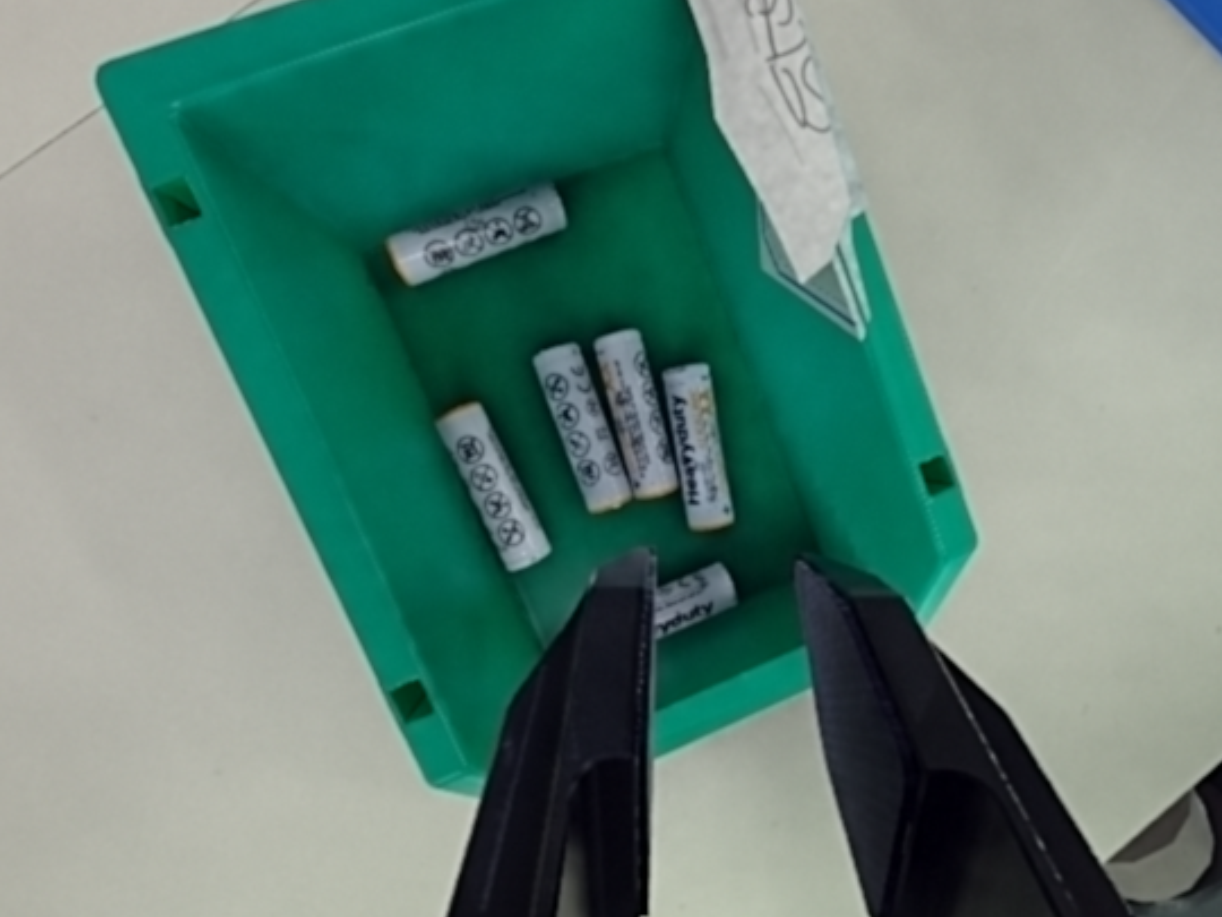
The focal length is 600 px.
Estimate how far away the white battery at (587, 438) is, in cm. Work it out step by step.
True span ≈ 4.9 cm
Edges: (553, 348), (613, 507)
Span in pixels = sqrt((613 - 553)^2 + (507 - 348)^2) = 170 px
Depth = focal length * true span / span in pixels = 600 * 4.9 / 170 = 17.3 cm
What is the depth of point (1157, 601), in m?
0.222
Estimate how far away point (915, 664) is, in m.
0.065
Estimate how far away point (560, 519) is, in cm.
19.0
